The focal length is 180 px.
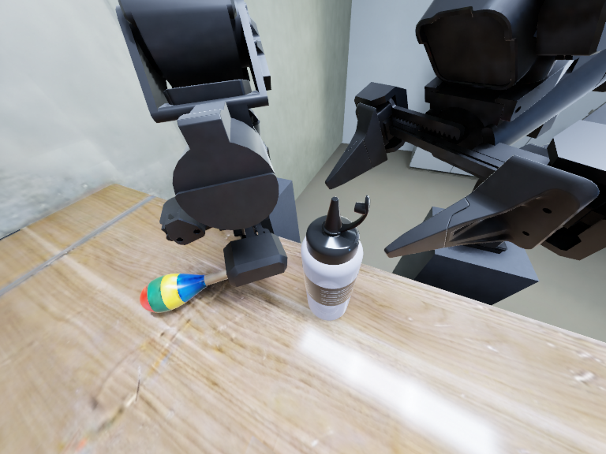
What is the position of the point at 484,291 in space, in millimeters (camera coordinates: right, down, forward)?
(342, 121, 331)

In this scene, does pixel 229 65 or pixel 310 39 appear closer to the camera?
pixel 229 65

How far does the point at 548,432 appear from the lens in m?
0.172

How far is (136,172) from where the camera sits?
0.628m

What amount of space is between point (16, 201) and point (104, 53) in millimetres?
456

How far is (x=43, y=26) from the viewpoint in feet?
1.341

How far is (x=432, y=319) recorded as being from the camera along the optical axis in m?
0.246

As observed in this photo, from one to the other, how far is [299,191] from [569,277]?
78.64 inches

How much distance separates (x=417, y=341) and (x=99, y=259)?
23.33 inches

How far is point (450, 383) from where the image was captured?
0.201 meters

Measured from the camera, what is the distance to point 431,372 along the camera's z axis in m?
0.208

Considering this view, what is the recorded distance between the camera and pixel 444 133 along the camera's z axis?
128 millimetres

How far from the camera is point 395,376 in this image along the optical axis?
20.8 centimetres

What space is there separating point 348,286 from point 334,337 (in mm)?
111

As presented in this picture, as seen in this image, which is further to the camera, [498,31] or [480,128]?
[480,128]

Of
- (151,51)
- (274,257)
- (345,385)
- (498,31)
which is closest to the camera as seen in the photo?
(498,31)

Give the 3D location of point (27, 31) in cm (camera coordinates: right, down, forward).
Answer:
(-61.8, -43.8, 39.4)
